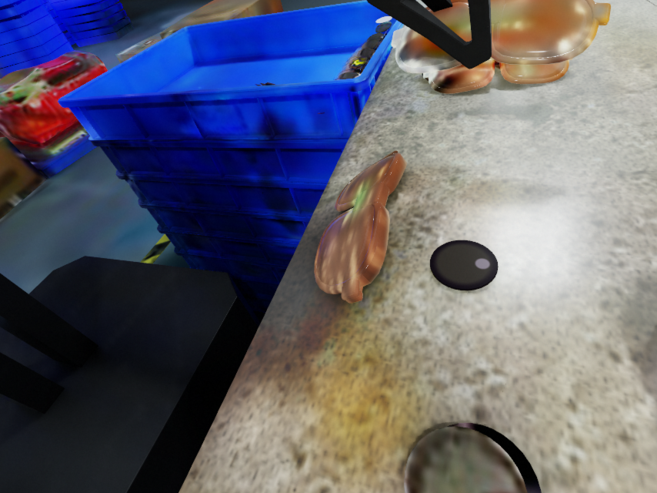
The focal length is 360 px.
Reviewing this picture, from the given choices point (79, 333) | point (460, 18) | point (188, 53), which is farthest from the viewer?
point (188, 53)

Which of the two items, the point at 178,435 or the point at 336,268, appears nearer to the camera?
the point at 336,268

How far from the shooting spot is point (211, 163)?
67.5 cm

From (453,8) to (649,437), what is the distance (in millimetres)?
241

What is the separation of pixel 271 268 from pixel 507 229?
72.1 centimetres

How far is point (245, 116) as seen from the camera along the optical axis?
0.57 metres

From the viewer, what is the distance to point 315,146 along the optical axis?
54.4cm

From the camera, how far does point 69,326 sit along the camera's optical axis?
74.3 centimetres

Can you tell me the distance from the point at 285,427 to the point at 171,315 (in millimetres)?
749

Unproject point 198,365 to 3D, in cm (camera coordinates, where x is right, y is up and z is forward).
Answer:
(-25.1, -23.1, 71.4)

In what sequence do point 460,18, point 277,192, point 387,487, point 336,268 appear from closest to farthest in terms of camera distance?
point 387,487, point 336,268, point 460,18, point 277,192

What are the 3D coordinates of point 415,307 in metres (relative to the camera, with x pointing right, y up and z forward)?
(0.043, -0.030, 0.174)

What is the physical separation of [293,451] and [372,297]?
77 millimetres

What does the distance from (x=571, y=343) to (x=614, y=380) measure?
18 mm

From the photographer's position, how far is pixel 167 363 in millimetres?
732

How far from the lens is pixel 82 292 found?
3.079ft

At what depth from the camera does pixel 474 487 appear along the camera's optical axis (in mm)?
117

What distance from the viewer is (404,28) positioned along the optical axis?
0.24 metres

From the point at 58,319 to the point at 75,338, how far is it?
2.28 inches

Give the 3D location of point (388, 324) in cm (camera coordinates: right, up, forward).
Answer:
(3.0, -3.7, 17.1)

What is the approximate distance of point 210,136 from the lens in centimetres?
62.1

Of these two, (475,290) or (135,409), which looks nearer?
(475,290)

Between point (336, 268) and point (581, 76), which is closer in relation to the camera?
point (336, 268)
